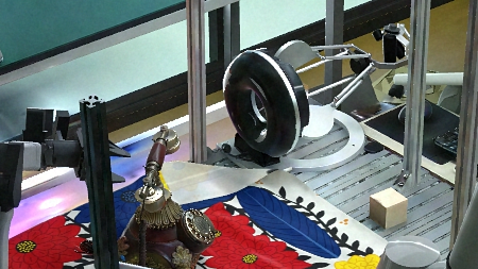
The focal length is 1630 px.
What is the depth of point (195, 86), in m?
3.689
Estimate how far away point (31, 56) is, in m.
4.292
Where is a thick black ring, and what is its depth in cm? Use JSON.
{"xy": [254, 93], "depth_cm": 378.0}
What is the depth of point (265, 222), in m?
3.598
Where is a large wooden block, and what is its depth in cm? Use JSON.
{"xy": [388, 212], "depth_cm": 353.1}
